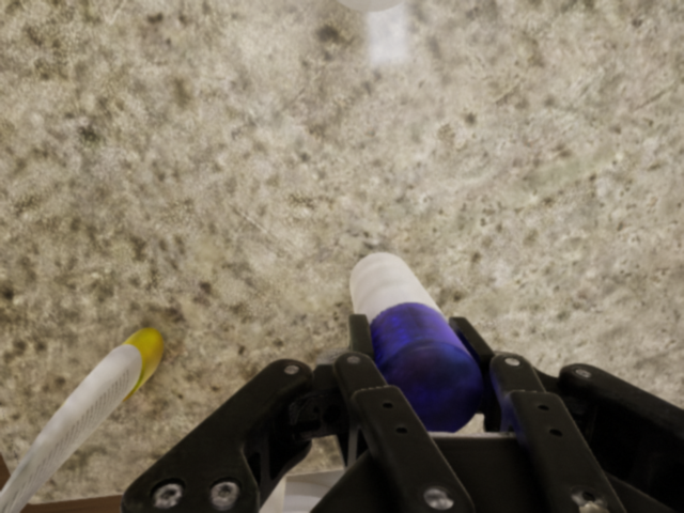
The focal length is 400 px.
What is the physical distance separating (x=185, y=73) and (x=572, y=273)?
10.57 inches

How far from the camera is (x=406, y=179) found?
246mm

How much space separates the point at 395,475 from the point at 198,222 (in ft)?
0.70

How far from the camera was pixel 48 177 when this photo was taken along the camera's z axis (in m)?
0.24

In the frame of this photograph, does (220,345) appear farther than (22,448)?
No

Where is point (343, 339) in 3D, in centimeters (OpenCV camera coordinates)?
(0.1, 5.7, 27.7)

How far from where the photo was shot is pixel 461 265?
10.39 inches

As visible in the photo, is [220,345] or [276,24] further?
[220,345]

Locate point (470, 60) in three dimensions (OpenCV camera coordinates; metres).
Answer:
(0.072, -0.110, 0.227)

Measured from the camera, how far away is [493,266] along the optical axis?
0.868 ft

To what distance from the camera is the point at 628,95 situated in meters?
0.24

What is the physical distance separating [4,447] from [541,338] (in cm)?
39.5

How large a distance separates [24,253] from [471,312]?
0.954 feet

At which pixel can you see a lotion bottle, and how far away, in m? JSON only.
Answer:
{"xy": [372, 283], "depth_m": 0.190}

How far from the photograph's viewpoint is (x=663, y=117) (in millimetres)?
240

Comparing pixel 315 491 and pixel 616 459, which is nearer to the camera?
pixel 616 459

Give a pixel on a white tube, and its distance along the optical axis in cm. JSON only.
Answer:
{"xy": [118, 368], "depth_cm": 22.1}

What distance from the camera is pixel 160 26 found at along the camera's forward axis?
0.715ft

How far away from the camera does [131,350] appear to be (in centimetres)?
24.1
